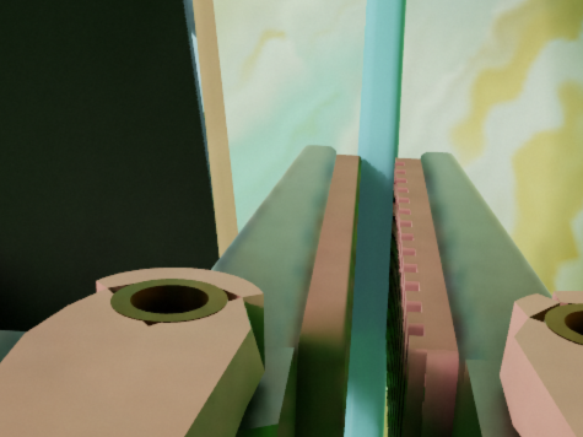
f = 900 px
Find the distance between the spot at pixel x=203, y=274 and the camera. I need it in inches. 2.0 in.
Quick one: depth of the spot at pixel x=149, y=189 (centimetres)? 70.0 cm.
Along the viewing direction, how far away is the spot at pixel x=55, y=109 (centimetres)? 73.0 cm.
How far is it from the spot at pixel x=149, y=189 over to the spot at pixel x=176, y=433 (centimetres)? 67.5 cm.
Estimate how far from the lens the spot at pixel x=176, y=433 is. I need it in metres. 0.034 m.
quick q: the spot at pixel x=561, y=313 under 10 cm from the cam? Yes.
